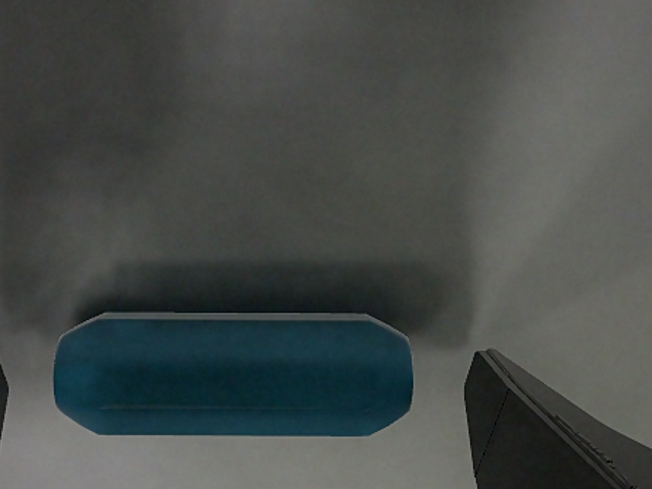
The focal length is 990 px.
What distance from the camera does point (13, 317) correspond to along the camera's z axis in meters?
0.150

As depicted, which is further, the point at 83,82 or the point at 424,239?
the point at 424,239

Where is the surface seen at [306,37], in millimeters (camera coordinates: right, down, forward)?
(-2, -23, 111)

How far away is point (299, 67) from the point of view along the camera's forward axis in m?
0.114

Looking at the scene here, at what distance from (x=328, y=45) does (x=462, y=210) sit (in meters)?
0.034

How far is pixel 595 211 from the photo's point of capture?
0.135 metres

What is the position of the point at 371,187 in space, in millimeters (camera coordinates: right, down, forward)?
(6, -8, 130)

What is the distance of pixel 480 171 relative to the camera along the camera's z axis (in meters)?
0.128

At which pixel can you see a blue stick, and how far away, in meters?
[301,373], 0.140 meters

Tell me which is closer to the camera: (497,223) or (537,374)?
(497,223)

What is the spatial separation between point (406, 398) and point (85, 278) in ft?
0.163

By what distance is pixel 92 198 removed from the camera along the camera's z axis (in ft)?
0.426

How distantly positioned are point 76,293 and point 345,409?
0.043 meters

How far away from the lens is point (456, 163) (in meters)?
0.127

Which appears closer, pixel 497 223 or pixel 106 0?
pixel 106 0

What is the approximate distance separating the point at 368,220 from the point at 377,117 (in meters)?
0.019

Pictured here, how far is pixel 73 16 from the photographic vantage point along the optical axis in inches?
4.21

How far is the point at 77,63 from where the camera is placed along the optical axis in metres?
0.112
